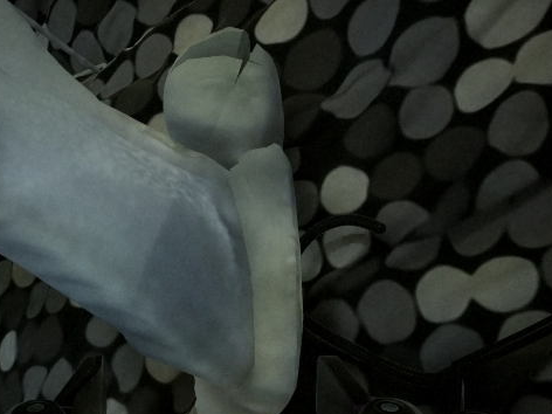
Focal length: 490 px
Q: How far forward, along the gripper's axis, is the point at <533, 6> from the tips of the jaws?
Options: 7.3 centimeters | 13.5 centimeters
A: 7.3 centimeters
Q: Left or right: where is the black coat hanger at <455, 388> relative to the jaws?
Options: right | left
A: right
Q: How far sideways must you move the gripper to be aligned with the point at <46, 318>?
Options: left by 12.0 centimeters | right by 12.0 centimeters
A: left by 12.0 centimeters
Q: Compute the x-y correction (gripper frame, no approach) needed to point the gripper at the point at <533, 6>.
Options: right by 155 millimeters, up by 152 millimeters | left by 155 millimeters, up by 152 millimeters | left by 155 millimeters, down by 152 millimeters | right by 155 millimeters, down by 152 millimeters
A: right by 155 millimeters, up by 152 millimeters
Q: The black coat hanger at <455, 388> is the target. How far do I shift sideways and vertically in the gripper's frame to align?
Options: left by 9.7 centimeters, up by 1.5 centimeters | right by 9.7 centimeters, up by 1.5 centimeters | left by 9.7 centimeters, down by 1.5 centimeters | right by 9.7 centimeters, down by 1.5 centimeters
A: right by 9.7 centimeters, down by 1.5 centimeters
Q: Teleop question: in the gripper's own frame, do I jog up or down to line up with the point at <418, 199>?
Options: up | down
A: up
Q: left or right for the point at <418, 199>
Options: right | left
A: right
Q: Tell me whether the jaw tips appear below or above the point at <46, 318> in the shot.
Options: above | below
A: below
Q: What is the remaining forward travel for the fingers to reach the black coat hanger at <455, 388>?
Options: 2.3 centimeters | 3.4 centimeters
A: 2.3 centimeters
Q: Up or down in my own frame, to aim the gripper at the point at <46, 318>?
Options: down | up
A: down
